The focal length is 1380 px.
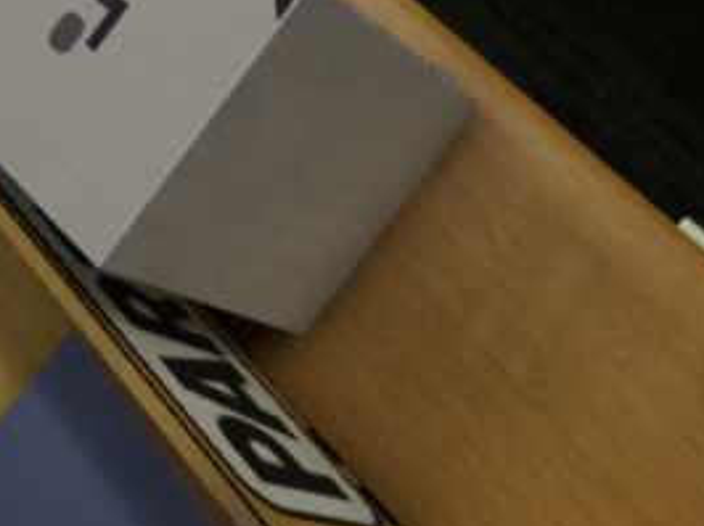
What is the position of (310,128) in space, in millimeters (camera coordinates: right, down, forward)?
(-10, -32, 330)

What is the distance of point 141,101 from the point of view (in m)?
0.311

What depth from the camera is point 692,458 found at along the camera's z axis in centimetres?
33.1

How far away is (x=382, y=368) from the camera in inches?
14.65

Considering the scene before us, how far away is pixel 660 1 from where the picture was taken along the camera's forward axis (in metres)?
1.406

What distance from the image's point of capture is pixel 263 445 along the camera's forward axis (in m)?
0.330

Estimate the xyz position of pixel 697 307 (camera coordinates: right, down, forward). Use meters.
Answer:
(0.081, 0.010, 0.338)

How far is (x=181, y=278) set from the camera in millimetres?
330

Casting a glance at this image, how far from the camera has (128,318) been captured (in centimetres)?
33.6

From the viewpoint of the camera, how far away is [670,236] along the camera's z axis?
34.6 centimetres

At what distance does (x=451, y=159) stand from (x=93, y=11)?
10.8cm

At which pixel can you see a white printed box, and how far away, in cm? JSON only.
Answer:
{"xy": [86, 93], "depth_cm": 32.0}
